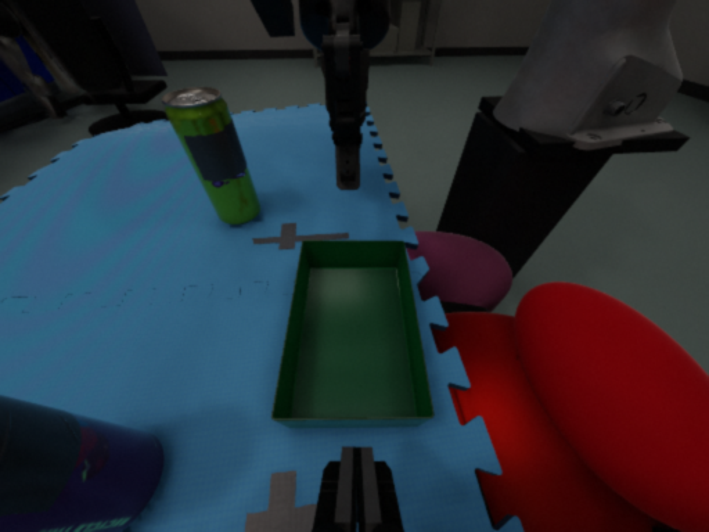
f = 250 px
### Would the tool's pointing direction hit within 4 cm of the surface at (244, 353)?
no

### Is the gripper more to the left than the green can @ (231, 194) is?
no

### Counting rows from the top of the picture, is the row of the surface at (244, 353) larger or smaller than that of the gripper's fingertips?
smaller

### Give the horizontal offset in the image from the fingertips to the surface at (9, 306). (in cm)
left 35.7 cm

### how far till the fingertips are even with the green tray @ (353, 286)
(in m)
0.170 m

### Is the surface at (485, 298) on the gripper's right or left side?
right

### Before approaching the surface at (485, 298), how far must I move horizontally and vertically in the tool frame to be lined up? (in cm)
right 19.4 cm and up 5.0 cm

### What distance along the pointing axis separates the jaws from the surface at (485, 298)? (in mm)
271 mm

